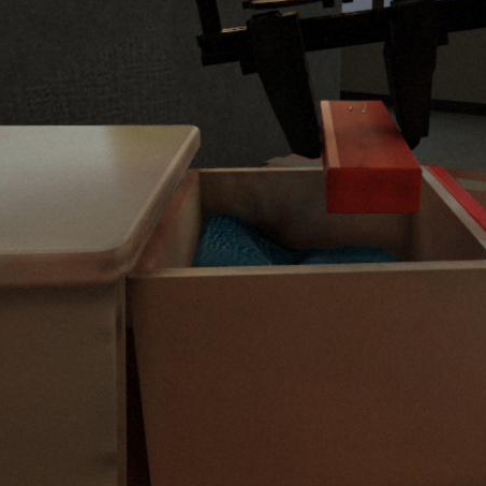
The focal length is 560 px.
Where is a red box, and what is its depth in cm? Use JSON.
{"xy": [392, 171], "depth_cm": 16.1}
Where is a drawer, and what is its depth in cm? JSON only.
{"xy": [262, 396], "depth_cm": 17.2}
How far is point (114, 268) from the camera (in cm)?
13.5
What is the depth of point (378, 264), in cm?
16.5
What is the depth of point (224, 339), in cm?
16.4
